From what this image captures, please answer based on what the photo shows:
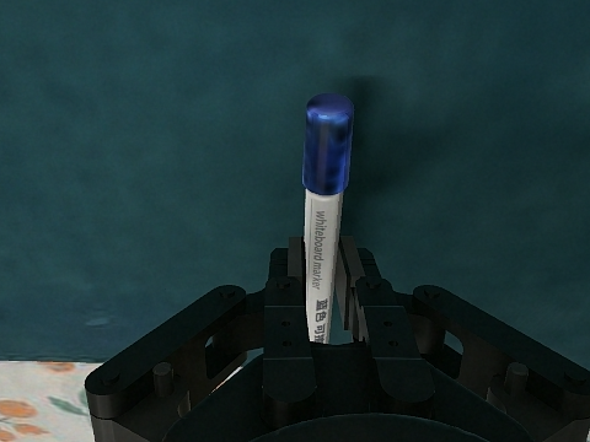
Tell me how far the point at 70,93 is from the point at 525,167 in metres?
0.18

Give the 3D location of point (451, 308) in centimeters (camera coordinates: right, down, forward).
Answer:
(4.8, 2.7, 15.9)

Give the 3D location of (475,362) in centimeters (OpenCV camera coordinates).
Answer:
(5.1, 4.0, 14.9)

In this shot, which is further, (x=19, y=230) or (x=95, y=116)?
(x=19, y=230)

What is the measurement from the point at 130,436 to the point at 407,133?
0.15 metres

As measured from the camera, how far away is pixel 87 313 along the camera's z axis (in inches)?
11.52

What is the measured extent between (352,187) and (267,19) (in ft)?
0.27

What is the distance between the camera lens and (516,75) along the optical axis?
19.0cm

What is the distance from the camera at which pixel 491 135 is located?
8.17 inches

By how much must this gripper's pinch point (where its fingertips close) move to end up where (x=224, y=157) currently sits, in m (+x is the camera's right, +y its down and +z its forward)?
(-0.040, -0.044, 0.006)

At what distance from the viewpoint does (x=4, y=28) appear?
18.0cm

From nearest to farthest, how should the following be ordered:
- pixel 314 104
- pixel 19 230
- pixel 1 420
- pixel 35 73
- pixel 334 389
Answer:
pixel 334 389
pixel 314 104
pixel 35 73
pixel 19 230
pixel 1 420

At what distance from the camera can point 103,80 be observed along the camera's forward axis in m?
0.19

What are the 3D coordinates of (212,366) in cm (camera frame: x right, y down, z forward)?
(-2.6, 4.6, 16.3)

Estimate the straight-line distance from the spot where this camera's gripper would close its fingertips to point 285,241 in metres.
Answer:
0.04

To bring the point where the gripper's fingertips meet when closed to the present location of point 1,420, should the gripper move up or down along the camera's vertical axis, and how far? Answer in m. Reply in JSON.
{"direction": "down", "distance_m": 0.131}

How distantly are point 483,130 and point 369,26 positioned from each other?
0.211 ft

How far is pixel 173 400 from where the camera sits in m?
0.13

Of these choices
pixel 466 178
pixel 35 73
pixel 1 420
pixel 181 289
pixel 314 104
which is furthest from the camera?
pixel 1 420

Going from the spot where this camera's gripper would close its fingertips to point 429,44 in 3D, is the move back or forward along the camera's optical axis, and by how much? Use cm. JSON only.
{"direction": "back", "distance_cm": 2.9}

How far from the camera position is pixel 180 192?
230 mm

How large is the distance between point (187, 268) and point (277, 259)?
81mm

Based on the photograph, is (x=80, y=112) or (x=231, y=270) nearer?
(x=80, y=112)

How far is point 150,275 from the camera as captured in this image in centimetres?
26.9

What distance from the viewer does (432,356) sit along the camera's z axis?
0.17m

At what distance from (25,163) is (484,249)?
0.698ft

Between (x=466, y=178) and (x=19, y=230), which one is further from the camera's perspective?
(x=19, y=230)
